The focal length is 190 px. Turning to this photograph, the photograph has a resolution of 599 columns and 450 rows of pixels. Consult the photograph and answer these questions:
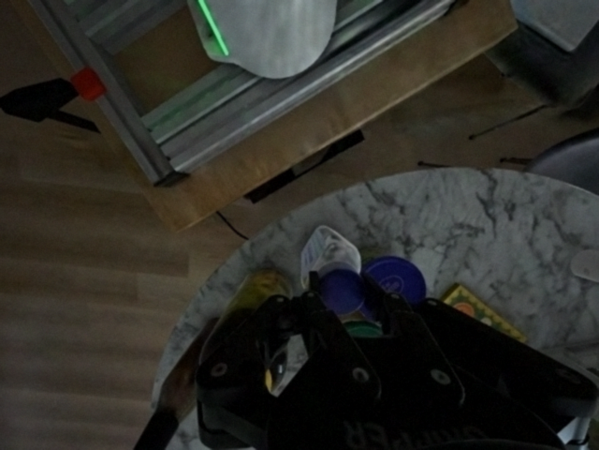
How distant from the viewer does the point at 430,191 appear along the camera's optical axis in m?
0.274

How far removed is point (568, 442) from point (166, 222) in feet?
1.314

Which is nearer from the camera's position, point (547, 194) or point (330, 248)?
point (330, 248)

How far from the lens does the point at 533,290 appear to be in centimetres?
30.1

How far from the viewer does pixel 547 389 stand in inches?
2.38

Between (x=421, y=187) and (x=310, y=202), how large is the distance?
164 mm

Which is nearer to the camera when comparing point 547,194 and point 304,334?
point 304,334

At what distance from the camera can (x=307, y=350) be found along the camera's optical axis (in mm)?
101

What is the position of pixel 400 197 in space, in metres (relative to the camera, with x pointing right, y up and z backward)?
(0.148, 0.041, -0.275)

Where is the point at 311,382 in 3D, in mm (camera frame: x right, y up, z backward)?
(4, -53, -63)

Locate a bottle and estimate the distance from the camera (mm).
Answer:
(329, 244), 175 mm

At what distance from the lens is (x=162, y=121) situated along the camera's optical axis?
0.255 m

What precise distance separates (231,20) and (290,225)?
22.4 centimetres

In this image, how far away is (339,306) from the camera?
14.6 cm

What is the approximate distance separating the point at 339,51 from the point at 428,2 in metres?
0.115

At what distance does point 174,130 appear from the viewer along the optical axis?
251 mm

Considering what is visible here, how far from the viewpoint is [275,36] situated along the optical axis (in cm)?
18.1
